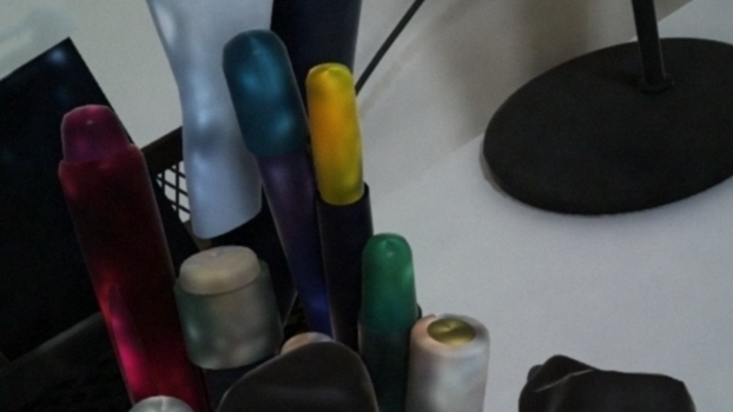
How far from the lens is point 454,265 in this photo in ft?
0.96

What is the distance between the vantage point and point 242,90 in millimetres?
76

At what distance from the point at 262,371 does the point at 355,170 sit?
0.02 m

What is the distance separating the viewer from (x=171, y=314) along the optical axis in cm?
9.5

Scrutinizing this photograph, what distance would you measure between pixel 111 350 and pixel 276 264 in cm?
3.1

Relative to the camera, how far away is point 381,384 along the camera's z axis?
0.09m

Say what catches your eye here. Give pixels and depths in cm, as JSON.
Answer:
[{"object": "red capped pen", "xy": [120, 200], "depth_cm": 8.8}]

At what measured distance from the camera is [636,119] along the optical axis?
30.8cm

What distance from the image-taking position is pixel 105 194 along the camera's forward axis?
87 mm

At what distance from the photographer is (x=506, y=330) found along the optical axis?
10.08 inches

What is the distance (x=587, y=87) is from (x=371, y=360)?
0.28 m

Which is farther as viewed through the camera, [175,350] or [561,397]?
[175,350]

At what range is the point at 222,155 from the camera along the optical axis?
9.2cm

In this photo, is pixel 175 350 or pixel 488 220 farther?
pixel 488 220

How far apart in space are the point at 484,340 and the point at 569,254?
7.94 inches

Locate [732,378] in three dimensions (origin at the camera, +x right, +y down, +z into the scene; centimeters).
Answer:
(10.1, 4.7, 21.2)

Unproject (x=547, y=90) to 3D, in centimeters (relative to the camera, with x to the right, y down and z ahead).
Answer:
(8.0, -5.1, 35.1)

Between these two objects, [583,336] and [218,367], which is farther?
[583,336]
